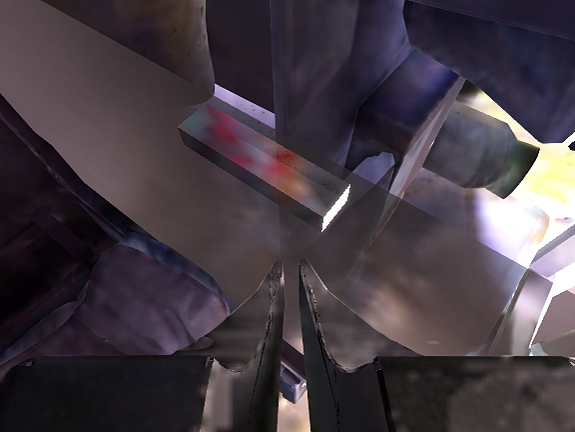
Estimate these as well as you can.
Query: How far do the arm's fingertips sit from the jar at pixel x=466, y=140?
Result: approx. 371 mm
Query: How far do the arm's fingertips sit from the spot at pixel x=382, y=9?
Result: approx. 178 mm
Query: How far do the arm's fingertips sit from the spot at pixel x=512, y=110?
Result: approx. 154 mm
